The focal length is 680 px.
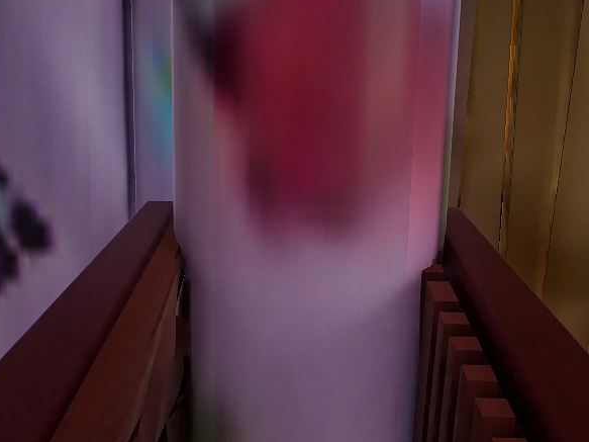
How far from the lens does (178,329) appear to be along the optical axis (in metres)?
0.064

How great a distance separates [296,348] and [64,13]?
0.253 ft

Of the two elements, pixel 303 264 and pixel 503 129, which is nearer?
pixel 303 264

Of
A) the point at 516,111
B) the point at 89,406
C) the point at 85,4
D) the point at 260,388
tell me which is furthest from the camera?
the point at 516,111

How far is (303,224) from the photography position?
2.26 inches

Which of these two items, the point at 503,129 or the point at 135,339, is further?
the point at 503,129

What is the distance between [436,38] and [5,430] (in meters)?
0.044

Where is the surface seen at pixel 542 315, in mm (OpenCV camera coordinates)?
(19, 7, 52)

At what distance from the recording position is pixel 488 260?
6.2 centimetres

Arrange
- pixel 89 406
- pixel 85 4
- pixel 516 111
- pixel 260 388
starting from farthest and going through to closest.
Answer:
pixel 516 111 → pixel 85 4 → pixel 260 388 → pixel 89 406

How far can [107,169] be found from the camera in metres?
0.119

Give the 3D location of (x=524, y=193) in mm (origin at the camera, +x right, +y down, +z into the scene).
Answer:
(46, -5, 136)

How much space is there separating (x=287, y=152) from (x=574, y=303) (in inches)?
4.12

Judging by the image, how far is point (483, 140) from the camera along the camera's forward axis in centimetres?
13.5

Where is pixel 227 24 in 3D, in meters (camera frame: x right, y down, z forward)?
(-0.005, -0.016, 0.056)

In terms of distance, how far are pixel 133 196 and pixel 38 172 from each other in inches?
0.73

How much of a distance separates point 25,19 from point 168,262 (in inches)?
2.67

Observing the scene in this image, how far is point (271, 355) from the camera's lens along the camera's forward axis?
60mm

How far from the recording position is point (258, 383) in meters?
0.061

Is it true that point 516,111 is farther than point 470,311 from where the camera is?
Yes

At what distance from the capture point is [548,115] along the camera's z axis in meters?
0.133

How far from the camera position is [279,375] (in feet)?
0.198
